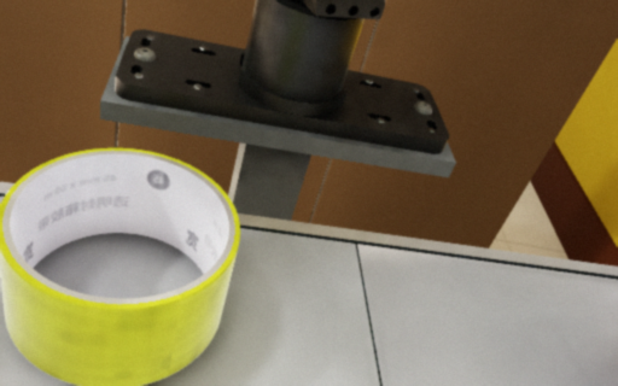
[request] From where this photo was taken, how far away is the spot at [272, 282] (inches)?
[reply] 10.8 in
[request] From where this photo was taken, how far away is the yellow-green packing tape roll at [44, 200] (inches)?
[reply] 9.2 in
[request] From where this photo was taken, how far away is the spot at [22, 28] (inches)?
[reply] 38.3 in
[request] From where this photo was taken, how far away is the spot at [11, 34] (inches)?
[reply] 38.5 in
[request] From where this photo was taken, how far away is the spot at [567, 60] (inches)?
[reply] 40.2 in
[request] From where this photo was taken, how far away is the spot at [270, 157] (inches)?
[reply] 14.9 in
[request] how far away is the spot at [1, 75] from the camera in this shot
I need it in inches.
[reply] 40.3 in
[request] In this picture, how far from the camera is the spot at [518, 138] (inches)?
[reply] 44.1 in
